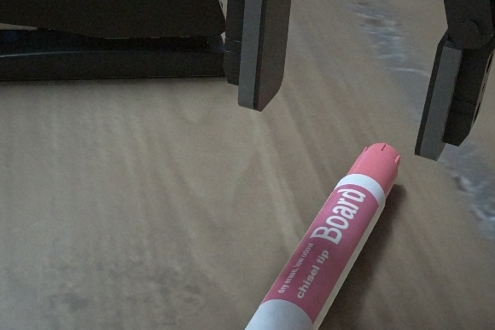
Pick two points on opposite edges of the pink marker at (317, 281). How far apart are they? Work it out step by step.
Physical size ~ 1.8 cm
Edge pixels: (286, 263), (336, 293)
Apparent size = sqrt((336 - 286)**2 + (293 - 263)**2) = 58 px
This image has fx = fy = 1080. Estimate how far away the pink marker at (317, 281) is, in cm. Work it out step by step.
Distance from the camera = focal length * physical size / apparent size = 1080 * 1.8 / 58 = 33.5 cm
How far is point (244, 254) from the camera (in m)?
0.36
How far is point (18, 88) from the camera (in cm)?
44.3
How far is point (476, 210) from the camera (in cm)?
39.5
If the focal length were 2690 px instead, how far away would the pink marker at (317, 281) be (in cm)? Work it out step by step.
Distance from the camera = focal length * physical size / apparent size = 2690 * 1.8 / 58 = 83.5 cm
